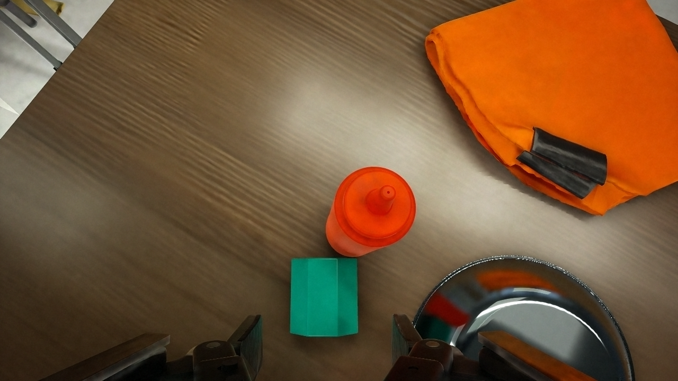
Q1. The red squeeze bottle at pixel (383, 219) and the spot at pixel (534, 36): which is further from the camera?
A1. the spot at pixel (534, 36)

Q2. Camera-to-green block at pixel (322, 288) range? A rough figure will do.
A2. approx. 20 centimeters

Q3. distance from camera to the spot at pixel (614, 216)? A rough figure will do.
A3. approx. 25 centimeters

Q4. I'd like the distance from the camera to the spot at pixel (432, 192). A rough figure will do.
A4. approx. 25 centimeters

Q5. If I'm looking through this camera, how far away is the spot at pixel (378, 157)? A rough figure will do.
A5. approx. 25 centimeters

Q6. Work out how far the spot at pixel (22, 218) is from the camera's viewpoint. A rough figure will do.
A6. approx. 25 centimeters

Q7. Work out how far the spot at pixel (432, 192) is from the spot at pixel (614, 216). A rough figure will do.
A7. approx. 12 centimeters

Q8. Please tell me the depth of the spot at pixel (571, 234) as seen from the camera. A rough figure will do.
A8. approx. 24 centimeters

